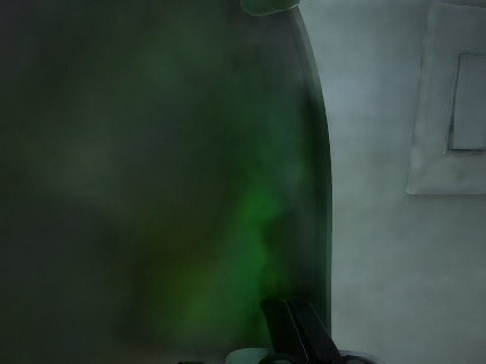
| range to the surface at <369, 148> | 0.371 m. |
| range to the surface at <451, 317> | 0.418 m. |
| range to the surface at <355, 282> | 0.388 m. |
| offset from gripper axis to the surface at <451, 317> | Right 0.169 m; down 0.103 m. |
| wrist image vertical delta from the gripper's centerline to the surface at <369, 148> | Up 0.022 m. |
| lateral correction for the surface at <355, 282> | Right. |
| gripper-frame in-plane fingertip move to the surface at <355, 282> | Right 0.090 m; down 0.067 m. |
